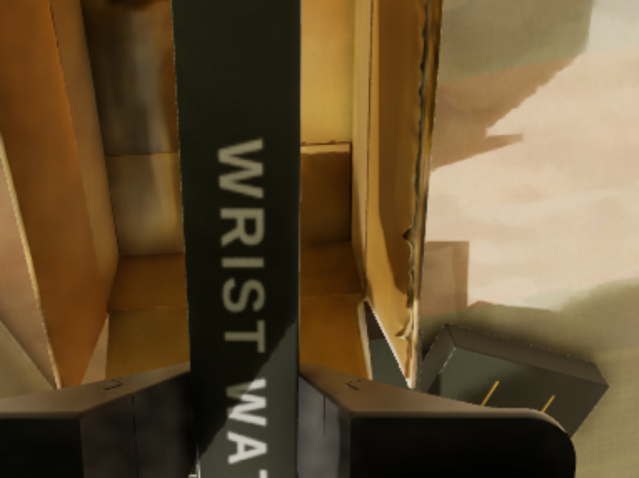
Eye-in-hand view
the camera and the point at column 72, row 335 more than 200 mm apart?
yes
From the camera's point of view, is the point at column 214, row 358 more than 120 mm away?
yes
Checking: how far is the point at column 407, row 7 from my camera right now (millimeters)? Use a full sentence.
In camera coordinates, the point at column 407, row 7 has a depth of 245 mm.
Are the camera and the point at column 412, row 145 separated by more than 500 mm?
no
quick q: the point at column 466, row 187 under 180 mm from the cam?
no
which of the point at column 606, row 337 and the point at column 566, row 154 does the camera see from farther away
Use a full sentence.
Of the two, the point at column 606, row 337 and the point at column 566, row 154, the farther is the point at column 606, row 337.
